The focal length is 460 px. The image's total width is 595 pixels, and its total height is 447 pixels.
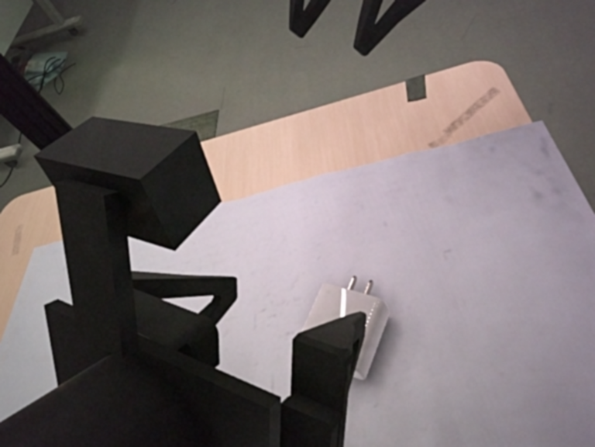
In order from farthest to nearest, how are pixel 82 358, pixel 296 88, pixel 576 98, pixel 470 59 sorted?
1. pixel 296 88
2. pixel 470 59
3. pixel 576 98
4. pixel 82 358

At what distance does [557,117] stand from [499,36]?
0.390 m

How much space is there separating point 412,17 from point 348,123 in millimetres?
1358

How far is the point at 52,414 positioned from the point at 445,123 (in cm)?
39.1

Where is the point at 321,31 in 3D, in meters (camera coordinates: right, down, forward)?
(0.090, -0.732, 1.749)

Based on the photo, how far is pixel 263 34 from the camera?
1866 millimetres

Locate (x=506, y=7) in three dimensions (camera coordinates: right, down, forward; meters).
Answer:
(0.680, -0.703, 1.492)

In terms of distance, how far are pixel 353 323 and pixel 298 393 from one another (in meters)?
0.044

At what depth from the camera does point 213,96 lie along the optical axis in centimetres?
173.0

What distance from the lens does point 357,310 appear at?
0.299m

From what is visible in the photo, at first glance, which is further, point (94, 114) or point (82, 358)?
point (94, 114)

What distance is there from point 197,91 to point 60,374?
1729mm

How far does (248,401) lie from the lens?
13.0cm

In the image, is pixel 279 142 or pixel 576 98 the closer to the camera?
pixel 279 142

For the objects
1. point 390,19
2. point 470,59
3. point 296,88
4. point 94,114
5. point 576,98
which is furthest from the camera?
point 94,114

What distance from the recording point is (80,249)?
0.410ft

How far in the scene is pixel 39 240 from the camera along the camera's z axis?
51.7 centimetres

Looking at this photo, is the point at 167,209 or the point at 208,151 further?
the point at 208,151

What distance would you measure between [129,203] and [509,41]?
1556mm

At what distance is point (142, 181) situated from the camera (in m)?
0.109

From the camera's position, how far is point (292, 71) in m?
1.664

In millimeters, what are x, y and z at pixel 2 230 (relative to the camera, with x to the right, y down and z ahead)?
(-353, 9, 549)

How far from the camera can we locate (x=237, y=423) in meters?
0.135
